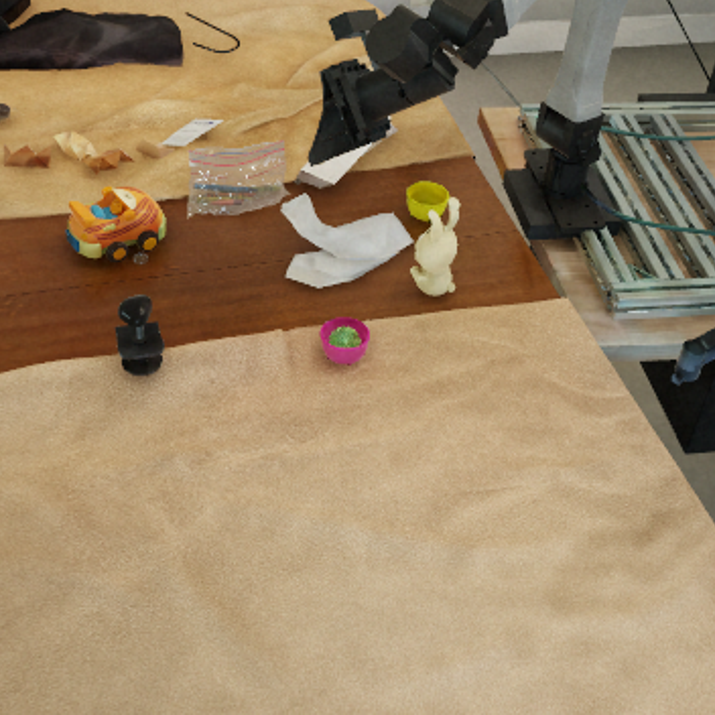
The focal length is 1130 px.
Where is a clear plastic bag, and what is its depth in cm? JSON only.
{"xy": [210, 185], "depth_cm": 154.6}
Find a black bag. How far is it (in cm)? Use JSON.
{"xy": [66, 35], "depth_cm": 175.9}
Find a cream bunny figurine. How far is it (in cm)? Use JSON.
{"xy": [427, 246], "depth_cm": 140.6}
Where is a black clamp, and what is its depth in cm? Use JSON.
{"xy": [133, 340], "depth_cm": 125.1}
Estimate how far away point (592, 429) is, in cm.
131.7
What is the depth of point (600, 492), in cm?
124.9
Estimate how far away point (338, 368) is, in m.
1.343
